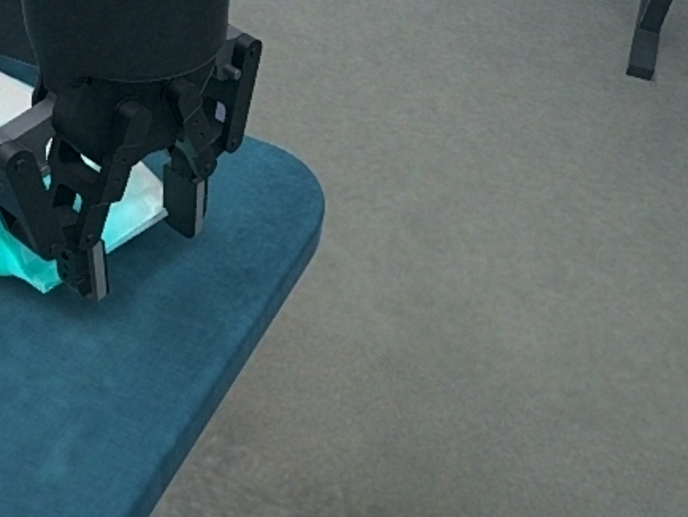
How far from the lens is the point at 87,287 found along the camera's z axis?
34.1cm

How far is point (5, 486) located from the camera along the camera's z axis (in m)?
0.296

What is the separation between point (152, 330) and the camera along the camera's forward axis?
0.361m

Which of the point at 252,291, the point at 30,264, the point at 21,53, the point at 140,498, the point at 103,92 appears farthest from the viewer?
the point at 21,53

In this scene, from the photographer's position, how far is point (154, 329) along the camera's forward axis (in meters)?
0.362

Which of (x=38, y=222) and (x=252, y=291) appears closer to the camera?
(x=38, y=222)

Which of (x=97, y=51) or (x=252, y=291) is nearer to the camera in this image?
(x=97, y=51)

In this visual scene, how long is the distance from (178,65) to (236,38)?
0.080 m

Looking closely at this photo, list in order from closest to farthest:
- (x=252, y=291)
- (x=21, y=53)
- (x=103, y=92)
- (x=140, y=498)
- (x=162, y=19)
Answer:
(x=162, y=19) → (x=103, y=92) → (x=140, y=498) → (x=252, y=291) → (x=21, y=53)

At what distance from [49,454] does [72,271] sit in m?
0.077

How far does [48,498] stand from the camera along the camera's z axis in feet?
0.965

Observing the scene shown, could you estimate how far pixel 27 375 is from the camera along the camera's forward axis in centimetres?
33.4

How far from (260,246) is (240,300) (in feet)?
0.138

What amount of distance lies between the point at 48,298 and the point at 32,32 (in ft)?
0.490

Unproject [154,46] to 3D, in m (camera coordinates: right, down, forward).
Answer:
(-0.065, -0.073, 0.255)

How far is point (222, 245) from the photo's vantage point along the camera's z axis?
410 millimetres

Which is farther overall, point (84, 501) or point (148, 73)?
point (84, 501)

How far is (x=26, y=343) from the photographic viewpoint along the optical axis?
346mm

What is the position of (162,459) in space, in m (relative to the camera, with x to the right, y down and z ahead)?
(-0.076, 0.084, 0.316)

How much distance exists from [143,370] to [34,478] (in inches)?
2.58

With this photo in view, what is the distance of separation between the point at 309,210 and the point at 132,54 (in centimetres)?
19.8

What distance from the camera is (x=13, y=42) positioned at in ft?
2.276

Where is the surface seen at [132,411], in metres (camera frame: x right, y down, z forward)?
(-0.092, 0.066, 0.327)
